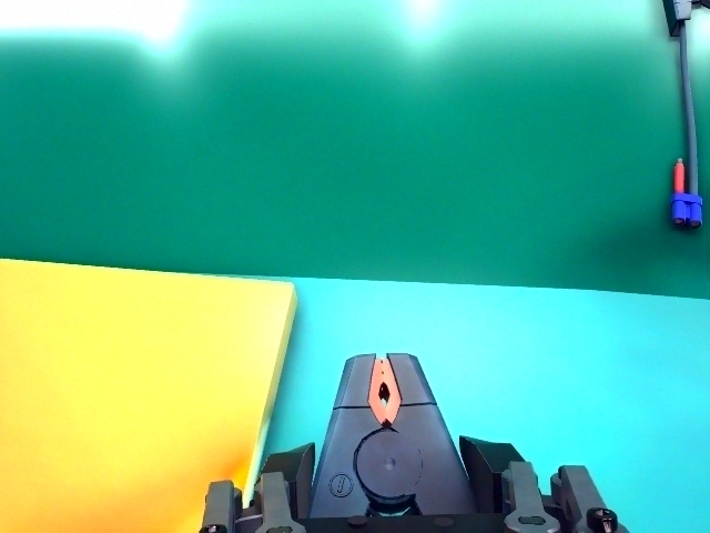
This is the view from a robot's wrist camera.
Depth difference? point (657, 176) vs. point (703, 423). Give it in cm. 12 centimetres.
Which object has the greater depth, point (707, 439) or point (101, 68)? Point (101, 68).
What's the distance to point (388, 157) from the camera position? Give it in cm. 46 centimetres.
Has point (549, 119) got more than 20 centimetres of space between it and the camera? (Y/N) Y.
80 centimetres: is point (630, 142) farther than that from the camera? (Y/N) N.
